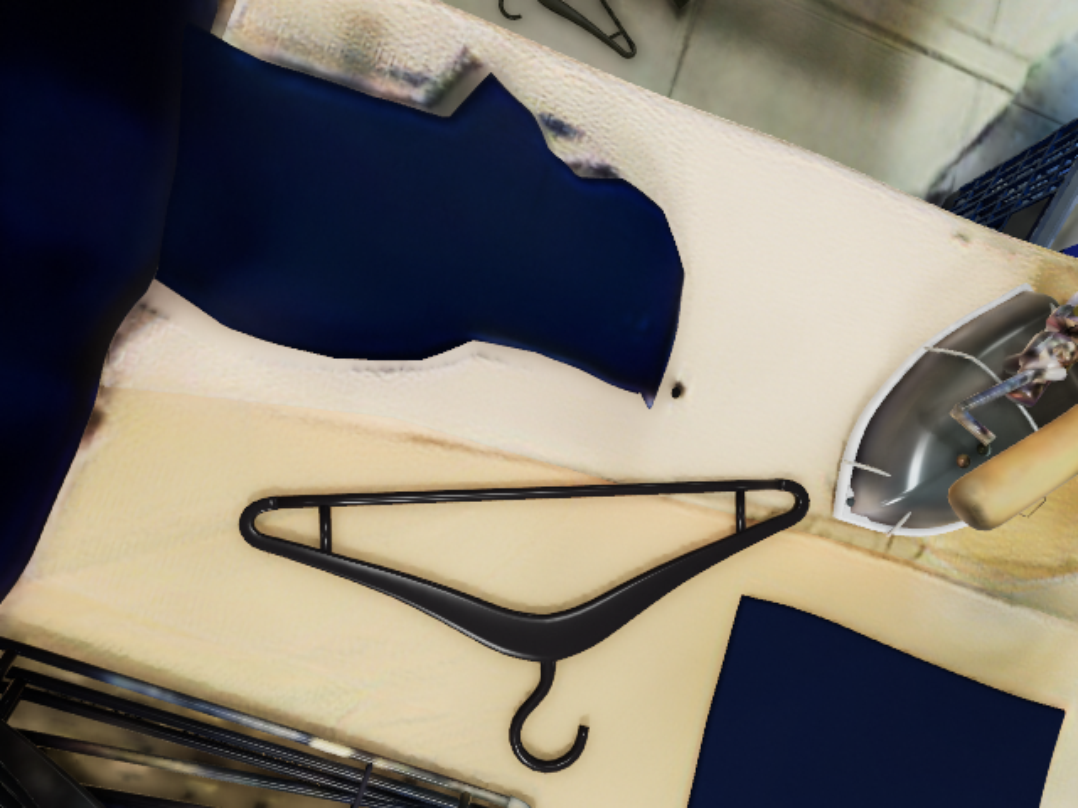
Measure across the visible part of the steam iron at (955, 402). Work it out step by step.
Real size ≈ 14.8 cm
Edges: (955, 321), (955, 530)
Size in pixels = 530 − 321 = 209 px
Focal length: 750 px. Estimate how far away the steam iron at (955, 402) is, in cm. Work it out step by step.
Depth = focal length × real size / size in pixels = 750 × 14.8 / 209 = 53.1 cm
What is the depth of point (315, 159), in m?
0.456
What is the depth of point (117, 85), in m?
0.373
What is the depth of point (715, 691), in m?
0.500
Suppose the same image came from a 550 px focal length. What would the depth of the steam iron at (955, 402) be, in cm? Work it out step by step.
Depth = focal length × real size / size in pixels = 550 × 14.8 / 209 = 38.9 cm
